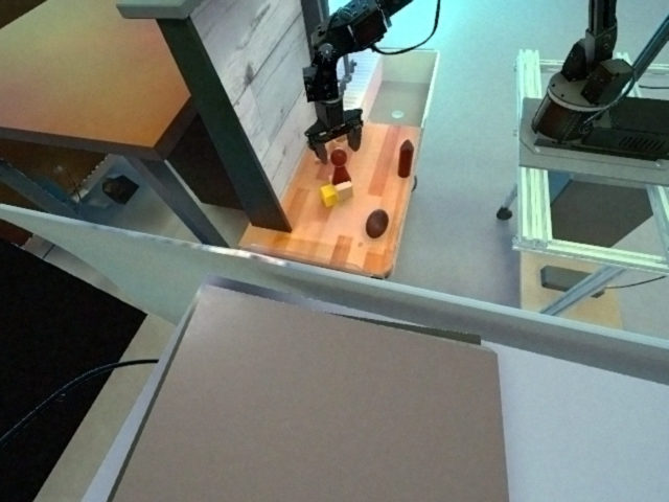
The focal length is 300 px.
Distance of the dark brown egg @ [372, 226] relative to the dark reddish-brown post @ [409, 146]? about 17.2 cm
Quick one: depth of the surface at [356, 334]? about 28.6 cm
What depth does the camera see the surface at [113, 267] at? about 68.4 cm
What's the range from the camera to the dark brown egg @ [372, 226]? about 52.3 cm
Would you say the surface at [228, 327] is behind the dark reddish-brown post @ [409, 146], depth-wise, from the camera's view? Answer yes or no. no
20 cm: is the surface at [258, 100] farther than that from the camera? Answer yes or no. yes
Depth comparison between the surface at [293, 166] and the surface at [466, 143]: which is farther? the surface at [466, 143]
